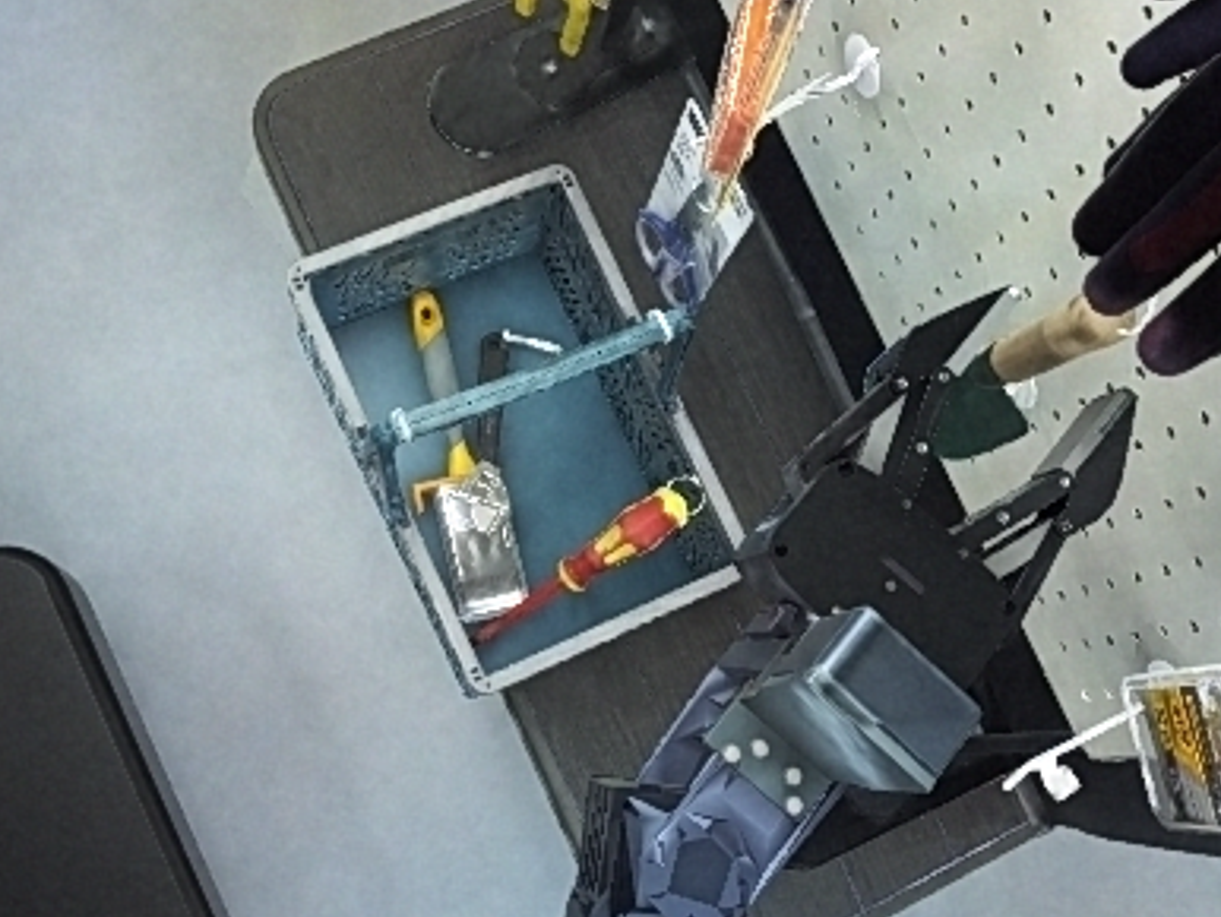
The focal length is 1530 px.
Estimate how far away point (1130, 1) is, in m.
0.57
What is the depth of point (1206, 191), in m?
0.39
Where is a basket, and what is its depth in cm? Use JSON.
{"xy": [561, 475], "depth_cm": 112.3}
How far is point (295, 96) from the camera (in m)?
1.14
